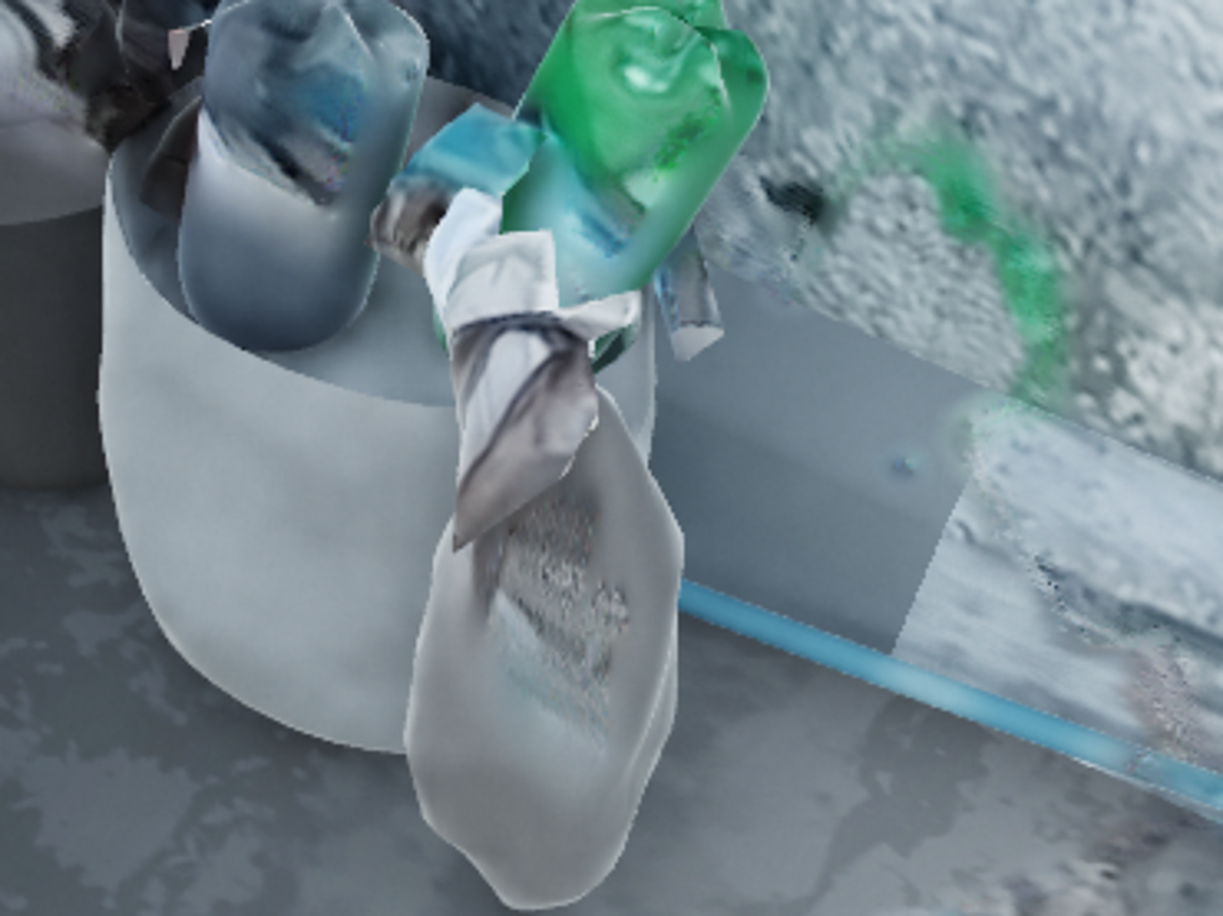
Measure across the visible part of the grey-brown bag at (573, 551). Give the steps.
Physical size ~ 10.2 cm
Edges: (436, 546), (683, 556)
Size in pixels = sqrt((683 - 436)**2 + (556 - 546)**2) = 247 px
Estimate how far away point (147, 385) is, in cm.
80.8
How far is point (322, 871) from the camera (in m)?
0.923
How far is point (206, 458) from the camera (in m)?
0.816
